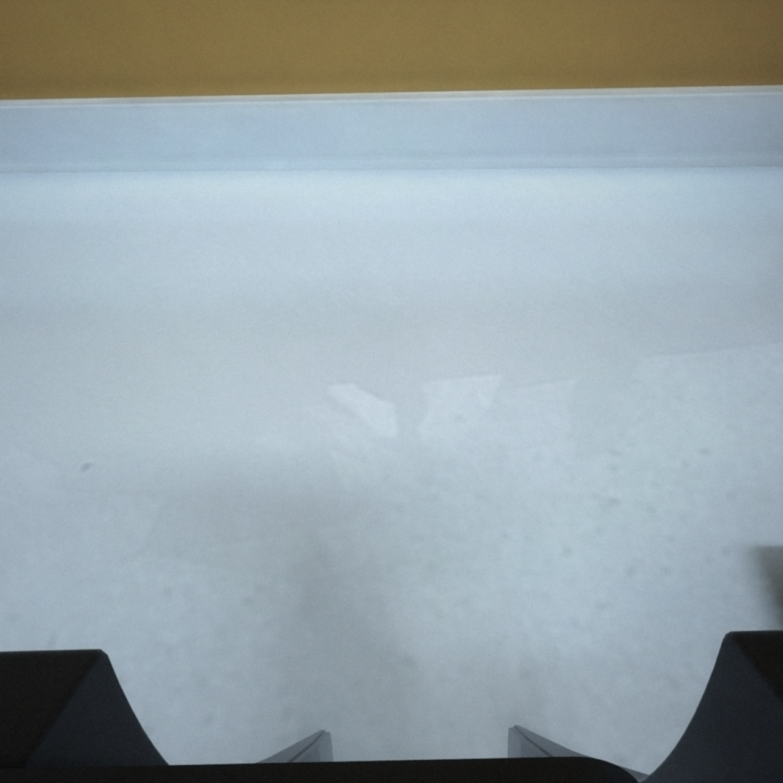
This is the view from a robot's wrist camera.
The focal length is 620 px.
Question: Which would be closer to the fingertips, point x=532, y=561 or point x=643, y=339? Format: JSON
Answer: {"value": "point x=532, y=561"}

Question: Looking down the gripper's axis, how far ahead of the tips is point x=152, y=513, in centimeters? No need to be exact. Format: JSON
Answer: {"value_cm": 12}

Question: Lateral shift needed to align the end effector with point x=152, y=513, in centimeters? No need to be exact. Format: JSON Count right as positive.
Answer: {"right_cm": -11}

